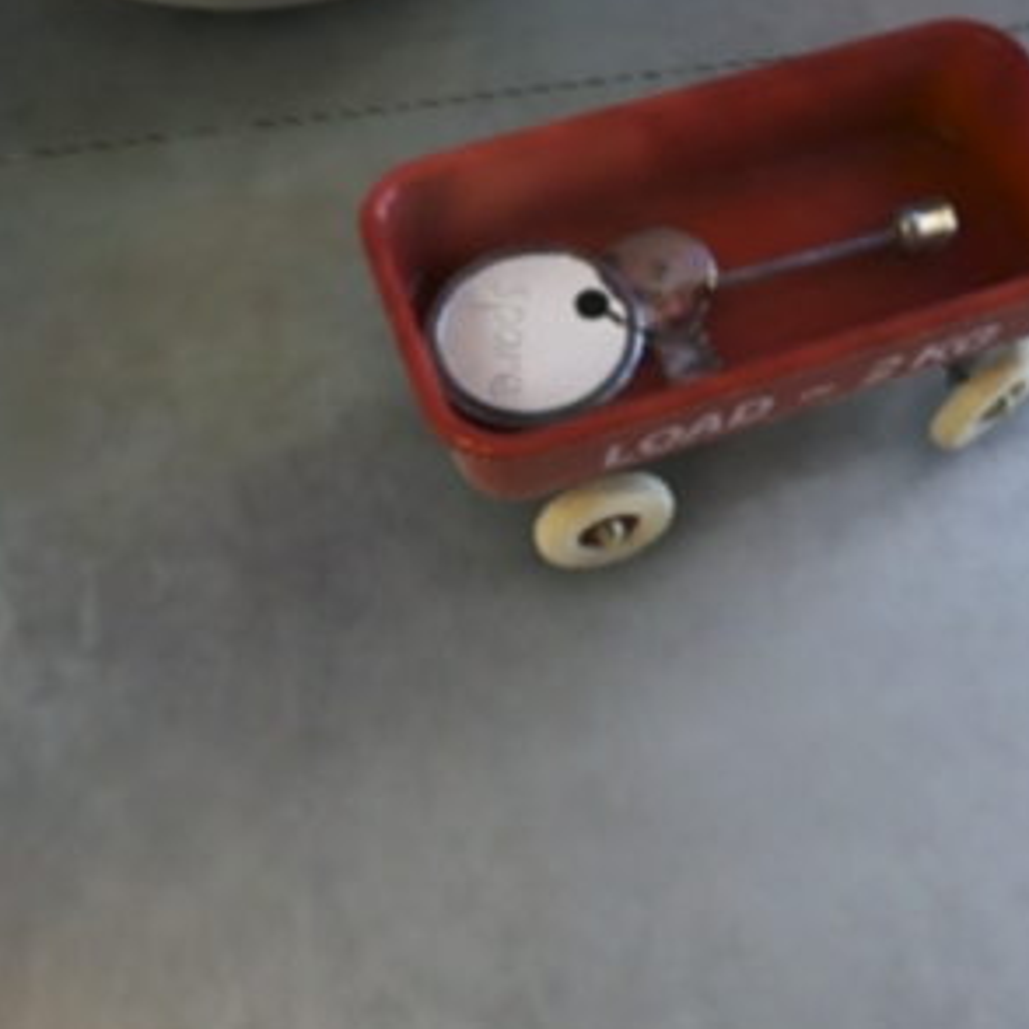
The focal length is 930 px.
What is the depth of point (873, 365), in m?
0.127
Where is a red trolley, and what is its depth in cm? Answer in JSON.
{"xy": [862, 155], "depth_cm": 15.1}
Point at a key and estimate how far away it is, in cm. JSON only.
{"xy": [572, 306], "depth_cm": 13.7}
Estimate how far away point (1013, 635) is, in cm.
14.8
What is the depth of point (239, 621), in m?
0.148
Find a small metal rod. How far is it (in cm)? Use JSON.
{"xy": [925, 236], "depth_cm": 13.8}
